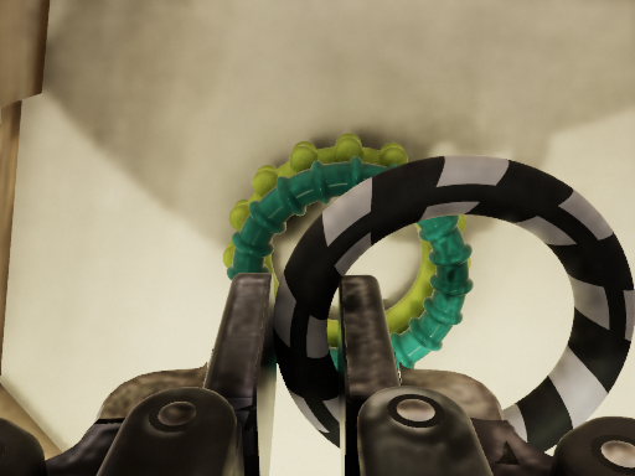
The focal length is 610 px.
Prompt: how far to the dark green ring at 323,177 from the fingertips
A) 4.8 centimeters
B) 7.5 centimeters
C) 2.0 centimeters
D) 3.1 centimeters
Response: A)

